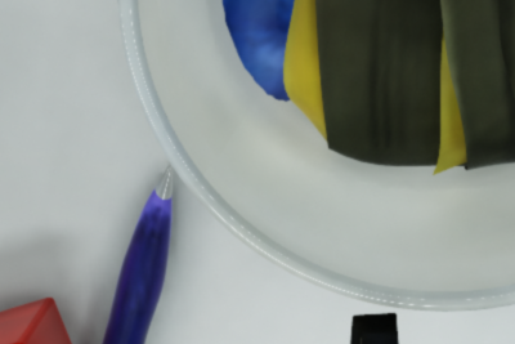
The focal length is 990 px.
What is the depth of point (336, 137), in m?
0.206
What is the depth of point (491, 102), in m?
0.195
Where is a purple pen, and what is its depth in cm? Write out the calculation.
Pixel: (130, 333)
Opposite edges: (123, 258), (166, 269)
Apparent size = √((166 − 123)² + (269 − 258)²) = 44 px
True size ≈ 1.1 cm
Distance from the camera = focal length × true size ÷ apparent size = 990 × 1.1 ÷ 44 = 24.8 cm
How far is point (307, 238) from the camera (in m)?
0.185
